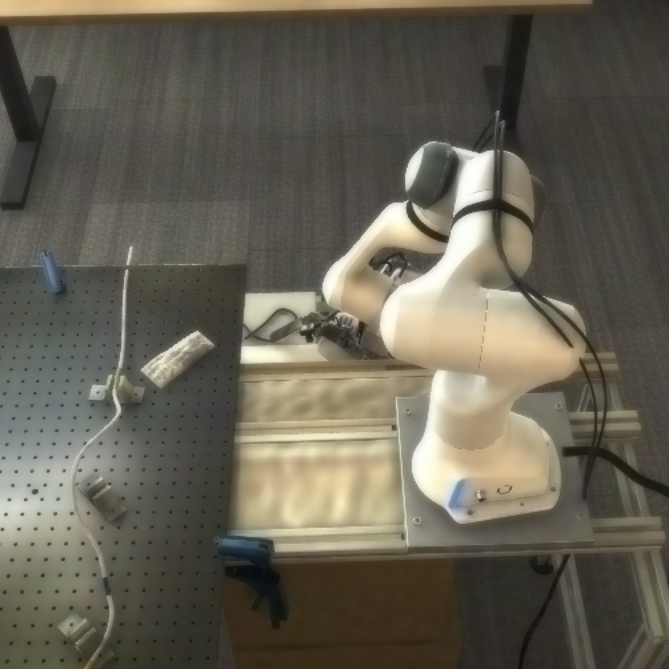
camera-to-point [77, 459] distance: 1.47 m
farther from lens, point [28, 516] or point [543, 136]: Point [543, 136]
farther from camera (the grey bracket fixture seen at [87, 644] vs point [24, 464]): Point [24, 464]
camera range to point [368, 427]: 1.65 m
the blue bar clamp seen at [232, 547] depth estimate: 1.47 m
sensor-to-point [160, 256] distance: 2.98 m
